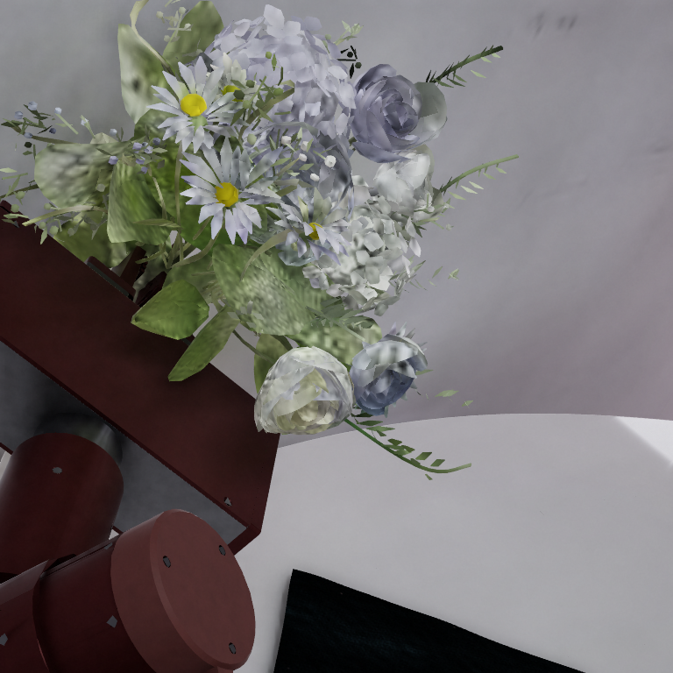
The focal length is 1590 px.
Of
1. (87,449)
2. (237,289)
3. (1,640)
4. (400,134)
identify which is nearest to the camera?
(1,640)

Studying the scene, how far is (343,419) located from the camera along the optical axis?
2.159 feet

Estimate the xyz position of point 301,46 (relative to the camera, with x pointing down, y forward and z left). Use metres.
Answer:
(-0.123, 0.674, 0.015)

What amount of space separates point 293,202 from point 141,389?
0.340 ft

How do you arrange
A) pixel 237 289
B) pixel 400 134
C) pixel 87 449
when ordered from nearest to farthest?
pixel 87 449 → pixel 237 289 → pixel 400 134

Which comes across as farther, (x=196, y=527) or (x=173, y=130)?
(x=173, y=130)

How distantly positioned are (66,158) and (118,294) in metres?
0.081

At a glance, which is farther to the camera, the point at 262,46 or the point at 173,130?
the point at 262,46

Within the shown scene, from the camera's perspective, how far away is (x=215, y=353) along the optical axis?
2.280ft

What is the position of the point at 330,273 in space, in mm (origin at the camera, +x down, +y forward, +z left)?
(-27, 697, 2)

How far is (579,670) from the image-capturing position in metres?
1.011

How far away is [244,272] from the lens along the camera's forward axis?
0.643m

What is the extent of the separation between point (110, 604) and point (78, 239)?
0.315m

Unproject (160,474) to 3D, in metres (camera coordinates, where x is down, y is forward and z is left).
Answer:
(0.056, 0.647, 0.071)

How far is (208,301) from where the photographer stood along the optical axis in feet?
2.453

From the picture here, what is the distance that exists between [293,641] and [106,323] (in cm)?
32.7

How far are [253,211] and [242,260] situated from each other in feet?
0.199

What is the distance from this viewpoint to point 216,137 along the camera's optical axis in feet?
2.205

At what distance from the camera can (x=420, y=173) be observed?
0.711 metres

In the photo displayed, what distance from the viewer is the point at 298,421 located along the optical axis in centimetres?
64.9

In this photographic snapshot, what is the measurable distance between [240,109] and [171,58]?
4.91 inches

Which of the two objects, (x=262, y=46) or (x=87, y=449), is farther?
(x=262, y=46)

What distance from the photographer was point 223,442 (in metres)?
0.682
